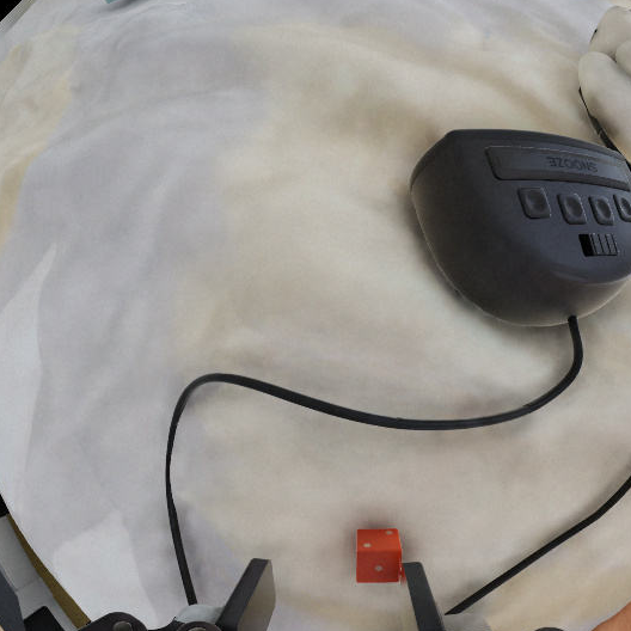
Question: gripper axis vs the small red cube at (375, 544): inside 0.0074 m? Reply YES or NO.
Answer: NO.

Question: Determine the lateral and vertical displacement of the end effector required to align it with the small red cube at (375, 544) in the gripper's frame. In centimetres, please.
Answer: The gripper should go 1.4 cm to the right and 1.2 cm up.

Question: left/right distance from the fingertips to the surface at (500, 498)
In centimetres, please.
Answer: About 6.4 cm to the right.

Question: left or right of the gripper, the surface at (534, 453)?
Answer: For the surface at (534, 453), it's right.

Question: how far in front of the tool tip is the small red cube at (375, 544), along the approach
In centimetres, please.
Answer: Around 0.8 cm forward.

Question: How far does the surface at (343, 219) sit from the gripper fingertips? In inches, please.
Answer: Something like 5.0 in.

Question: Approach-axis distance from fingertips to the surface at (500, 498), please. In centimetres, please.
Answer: Around 2.0 cm forward.

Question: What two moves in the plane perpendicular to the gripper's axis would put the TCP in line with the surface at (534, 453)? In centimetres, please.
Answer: The in-plane displacement from the gripper axis to the surface at (534, 453) amounts to 7.3 cm to the right and 4.2 cm up.

